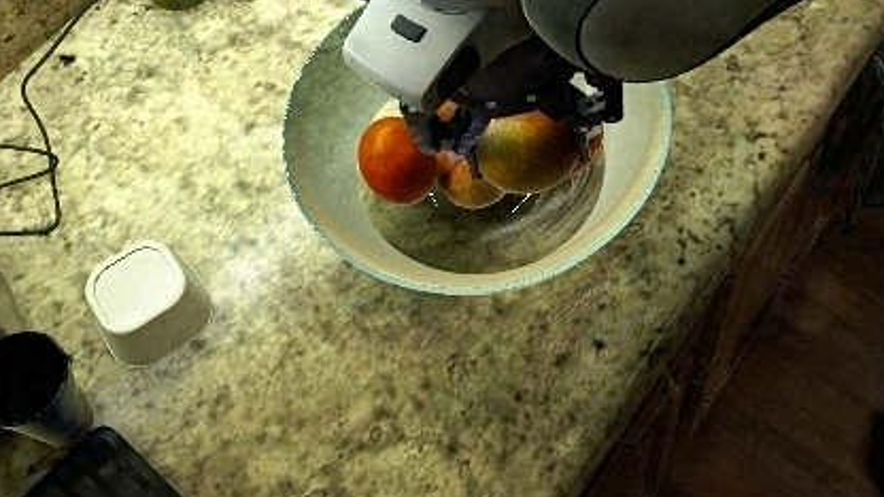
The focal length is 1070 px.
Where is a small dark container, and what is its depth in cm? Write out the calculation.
Pixel: (5, 396)
Endpoints: (20, 433), (53, 337)
Size in pixels = √((53 − 20)² + (433 − 337)²) = 102 px
Physical size ≈ 6.6 cm
Distance = focal length × physical size / size in pixels = 1070 × 6.6 / 102 = 69.2 cm
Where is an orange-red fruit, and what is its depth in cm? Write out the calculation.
Pixel: (389, 162)
Endpoints: (366, 129), (423, 197)
Size in pixels = √((423 − 366)² + (197 − 129)²) = 89 px
Physical size ≈ 6.8 cm
Distance = focal length × physical size / size in pixels = 1070 × 6.8 / 89 = 81.8 cm
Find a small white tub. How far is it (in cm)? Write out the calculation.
Pixel: (130, 285)
Endpoints: (117, 255), (178, 350)
Size in pixels = √((178 − 117)² + (350 − 255)²) = 113 px
Physical size ≈ 8.7 cm
Distance = focal length × physical size / size in pixels = 1070 × 8.7 / 113 = 82.4 cm
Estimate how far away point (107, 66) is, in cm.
99.7
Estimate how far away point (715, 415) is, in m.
1.680
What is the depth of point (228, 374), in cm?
81.5
